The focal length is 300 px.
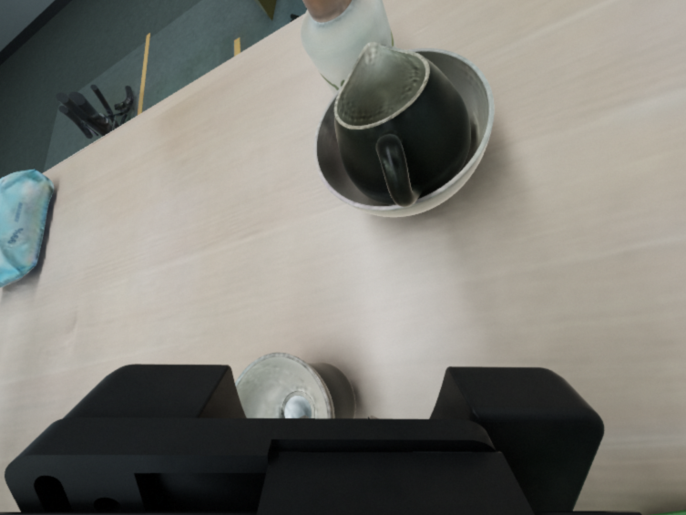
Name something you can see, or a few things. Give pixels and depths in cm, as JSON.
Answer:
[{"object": "black pitcher", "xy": [415, 118], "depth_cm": 15.3}]

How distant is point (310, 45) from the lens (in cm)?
21.8

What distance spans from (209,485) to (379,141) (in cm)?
13.9

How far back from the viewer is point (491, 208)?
0.208 m

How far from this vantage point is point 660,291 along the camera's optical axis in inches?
6.37

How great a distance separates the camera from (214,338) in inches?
11.20

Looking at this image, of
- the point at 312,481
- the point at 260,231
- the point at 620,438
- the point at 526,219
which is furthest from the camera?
the point at 260,231

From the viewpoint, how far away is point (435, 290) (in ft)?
0.694

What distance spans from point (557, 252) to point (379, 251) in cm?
11.8

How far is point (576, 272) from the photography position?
0.589 ft

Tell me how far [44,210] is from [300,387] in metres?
0.546

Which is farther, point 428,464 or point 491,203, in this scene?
point 491,203

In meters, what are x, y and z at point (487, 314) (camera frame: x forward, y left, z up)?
(0.194, -0.095, -0.036)

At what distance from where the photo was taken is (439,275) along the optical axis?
21.2cm

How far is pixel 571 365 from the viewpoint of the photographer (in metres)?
0.171

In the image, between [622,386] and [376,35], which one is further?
[376,35]

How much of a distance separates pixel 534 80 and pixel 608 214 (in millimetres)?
114

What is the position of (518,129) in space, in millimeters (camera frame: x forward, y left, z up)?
(212, -130, 95)
